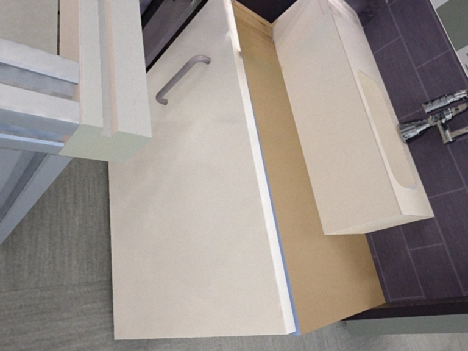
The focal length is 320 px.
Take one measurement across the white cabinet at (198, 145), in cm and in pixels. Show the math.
Actual span ≈ 46.0 cm
Endpoints: (194, 17), (204, 336)
Apparent span = √((204 - 194)² + (336 - 17)²) = 319 px
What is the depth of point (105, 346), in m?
0.59
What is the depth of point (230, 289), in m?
0.37
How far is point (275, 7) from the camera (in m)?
0.50
